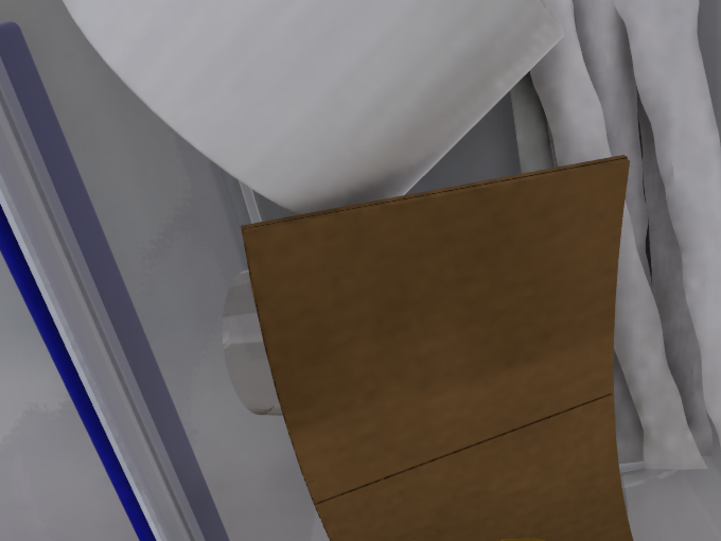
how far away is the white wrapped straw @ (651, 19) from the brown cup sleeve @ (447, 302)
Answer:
Measured in 3D, the distance from the brown cup sleeve @ (447, 302) to the white wrapped straw @ (651, 19) is 64 mm.
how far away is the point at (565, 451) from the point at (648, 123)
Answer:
Measured in 3D, the distance from the point at (648, 123) to the point at (565, 451) is 65 mm.
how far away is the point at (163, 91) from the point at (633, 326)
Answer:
Measured in 3D, the distance from the point at (633, 326) to the point at (163, 91) is 106 mm.
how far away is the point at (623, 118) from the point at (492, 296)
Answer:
Measured in 3D, the distance from the point at (492, 296) to the point at (623, 118) is 52 mm.
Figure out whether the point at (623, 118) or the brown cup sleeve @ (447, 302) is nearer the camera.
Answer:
Of the brown cup sleeve @ (447, 302) and the point at (623, 118), the camera is closer to the brown cup sleeve @ (447, 302).
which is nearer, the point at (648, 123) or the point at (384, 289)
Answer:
Checking the point at (648, 123) against the point at (384, 289), the one with less depth is the point at (384, 289).
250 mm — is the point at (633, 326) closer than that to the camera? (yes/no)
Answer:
yes
